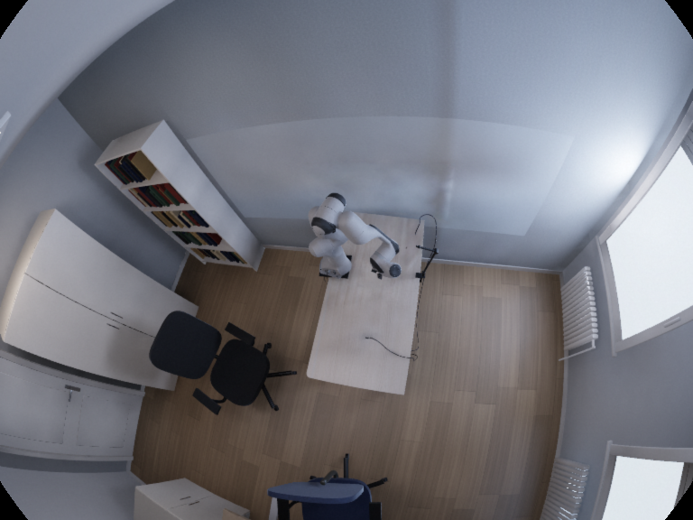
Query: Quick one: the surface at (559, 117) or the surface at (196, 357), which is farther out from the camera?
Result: The surface at (196, 357).
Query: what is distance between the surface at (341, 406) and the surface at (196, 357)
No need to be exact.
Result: 1.2 metres.
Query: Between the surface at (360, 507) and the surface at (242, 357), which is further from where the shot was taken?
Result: The surface at (242, 357).
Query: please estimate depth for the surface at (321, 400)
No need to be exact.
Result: 2.2 metres.
